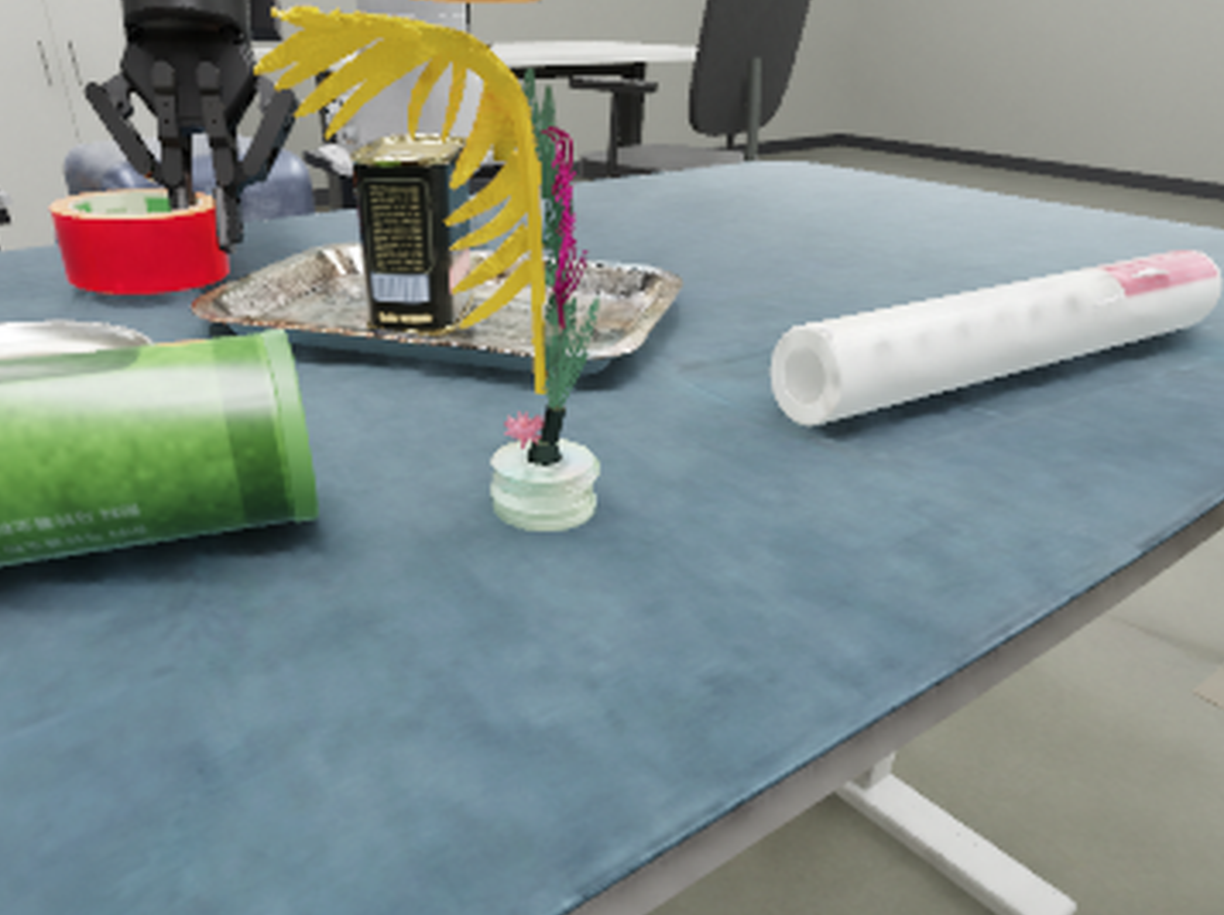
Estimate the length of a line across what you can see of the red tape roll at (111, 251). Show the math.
Actual size ~ 9.4 cm
Edges: (58, 249), (215, 234)
Size in the image = sqrt((215 - 58)**2 + (249 - 234)**2) = 158 px
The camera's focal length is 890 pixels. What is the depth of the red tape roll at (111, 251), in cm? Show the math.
Depth = focal length * actual size / size in the image = 890 * 9.4 / 158 = 52.9 cm
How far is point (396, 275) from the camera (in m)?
0.48
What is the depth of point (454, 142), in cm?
52.2
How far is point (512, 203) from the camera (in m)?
0.29
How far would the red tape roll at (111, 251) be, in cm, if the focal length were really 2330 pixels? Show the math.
Depth = focal length * actual size / size in the image = 2330 * 9.4 / 158 = 138.6 cm
